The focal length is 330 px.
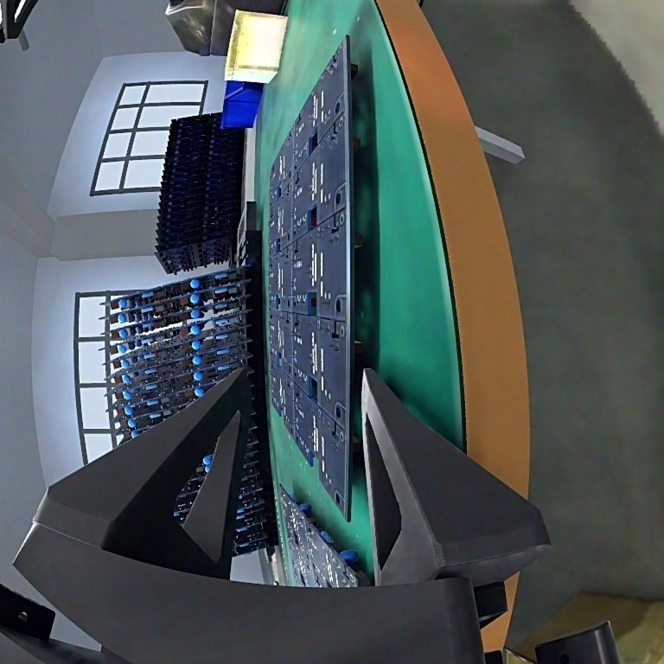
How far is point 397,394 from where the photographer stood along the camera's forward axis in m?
0.105

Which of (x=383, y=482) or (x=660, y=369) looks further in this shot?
(x=660, y=369)

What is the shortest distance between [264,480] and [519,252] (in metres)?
0.848

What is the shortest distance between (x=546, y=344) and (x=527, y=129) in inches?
23.77

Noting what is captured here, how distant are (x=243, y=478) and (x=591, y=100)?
3.425 ft

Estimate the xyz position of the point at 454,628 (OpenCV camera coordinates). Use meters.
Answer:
(0.014, 0.035, 0.026)

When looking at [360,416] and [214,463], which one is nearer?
[214,463]

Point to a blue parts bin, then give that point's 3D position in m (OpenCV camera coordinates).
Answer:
(245, 103), at (-0.139, -0.369, 0.435)

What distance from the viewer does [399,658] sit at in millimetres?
24

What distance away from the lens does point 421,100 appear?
0.088 meters

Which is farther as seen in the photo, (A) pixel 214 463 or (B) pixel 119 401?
(B) pixel 119 401

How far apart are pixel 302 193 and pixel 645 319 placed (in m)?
0.739

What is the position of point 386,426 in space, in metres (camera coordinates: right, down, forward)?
(0.012, 0.021, 0.070)

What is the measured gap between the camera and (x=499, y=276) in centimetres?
8.6

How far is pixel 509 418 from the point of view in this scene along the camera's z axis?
0.081 metres

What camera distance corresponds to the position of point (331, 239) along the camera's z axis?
4.81 inches

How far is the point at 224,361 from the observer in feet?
1.106

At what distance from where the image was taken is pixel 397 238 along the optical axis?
10.1cm

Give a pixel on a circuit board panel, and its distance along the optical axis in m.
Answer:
(326, 111), 0.123 m
